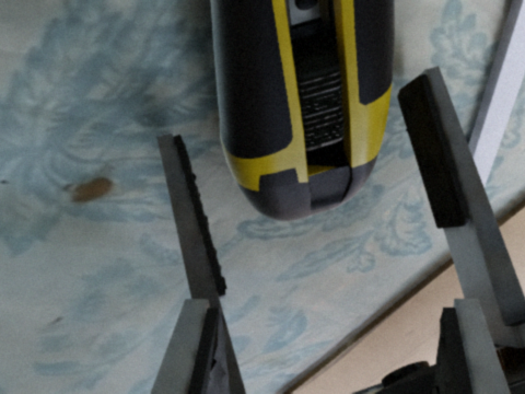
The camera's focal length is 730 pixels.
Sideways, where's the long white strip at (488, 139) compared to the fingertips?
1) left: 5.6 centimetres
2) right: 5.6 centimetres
2)
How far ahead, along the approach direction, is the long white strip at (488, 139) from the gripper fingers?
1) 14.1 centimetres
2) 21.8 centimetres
1)
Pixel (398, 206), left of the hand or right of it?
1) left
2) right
2)
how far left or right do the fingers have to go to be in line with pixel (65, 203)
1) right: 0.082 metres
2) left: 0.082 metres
2)
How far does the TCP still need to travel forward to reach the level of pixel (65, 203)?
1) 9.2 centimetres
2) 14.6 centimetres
1)
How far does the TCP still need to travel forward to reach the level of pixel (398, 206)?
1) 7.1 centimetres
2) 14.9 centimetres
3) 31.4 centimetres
2)
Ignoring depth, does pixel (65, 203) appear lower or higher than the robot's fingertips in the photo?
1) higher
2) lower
1)
